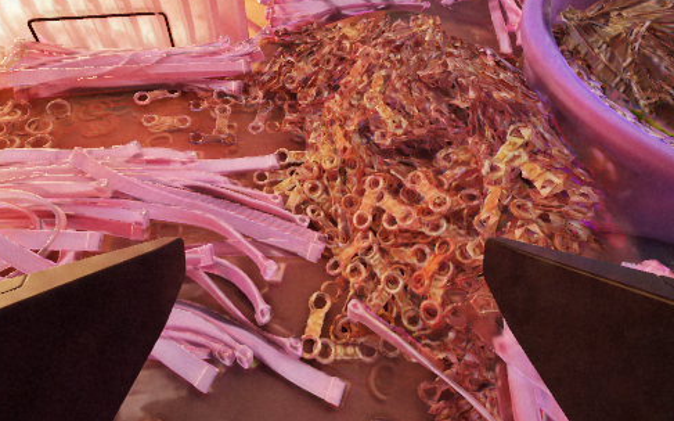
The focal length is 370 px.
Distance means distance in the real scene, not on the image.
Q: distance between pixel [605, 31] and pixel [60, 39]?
65.2 centimeters
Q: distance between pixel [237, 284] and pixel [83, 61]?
33.5 centimeters
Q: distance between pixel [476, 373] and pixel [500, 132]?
20.9 centimeters
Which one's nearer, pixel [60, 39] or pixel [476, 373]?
pixel [476, 373]
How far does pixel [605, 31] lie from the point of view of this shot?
40.9 centimeters
